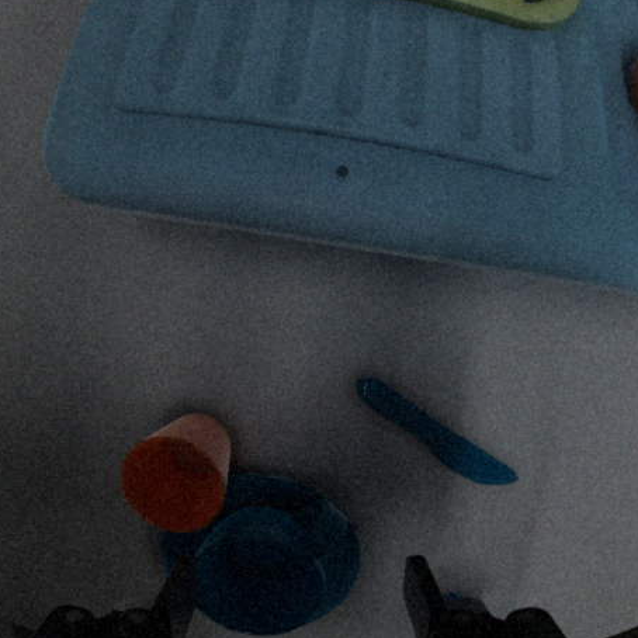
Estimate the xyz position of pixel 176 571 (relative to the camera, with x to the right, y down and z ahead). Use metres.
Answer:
(-0.048, 0.089, 0.135)

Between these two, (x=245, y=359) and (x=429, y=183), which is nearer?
(x=429, y=183)

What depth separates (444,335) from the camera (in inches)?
8.40

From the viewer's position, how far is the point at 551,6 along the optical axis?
0.326 ft

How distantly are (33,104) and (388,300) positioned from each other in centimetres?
22.1

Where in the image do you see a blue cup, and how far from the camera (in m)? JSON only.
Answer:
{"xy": [253, 557], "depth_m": 0.206}

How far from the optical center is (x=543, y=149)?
106mm

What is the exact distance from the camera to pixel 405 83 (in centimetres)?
10.4

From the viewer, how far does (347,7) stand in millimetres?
101

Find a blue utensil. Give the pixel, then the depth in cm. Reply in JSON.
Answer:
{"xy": [485, 472], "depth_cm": 21.6}

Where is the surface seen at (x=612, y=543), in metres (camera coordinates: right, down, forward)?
(0.188, 0.153, 0.228)

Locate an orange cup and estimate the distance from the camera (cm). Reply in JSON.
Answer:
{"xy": [180, 479], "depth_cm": 19.5}

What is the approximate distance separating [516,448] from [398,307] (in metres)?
0.10

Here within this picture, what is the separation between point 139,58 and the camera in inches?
3.85

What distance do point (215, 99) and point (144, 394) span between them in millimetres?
153

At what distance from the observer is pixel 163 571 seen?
0.694 ft

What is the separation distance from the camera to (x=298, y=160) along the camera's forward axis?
4.10 inches

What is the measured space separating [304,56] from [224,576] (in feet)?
0.73

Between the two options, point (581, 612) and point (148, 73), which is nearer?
point (148, 73)

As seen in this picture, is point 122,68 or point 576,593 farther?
point 576,593
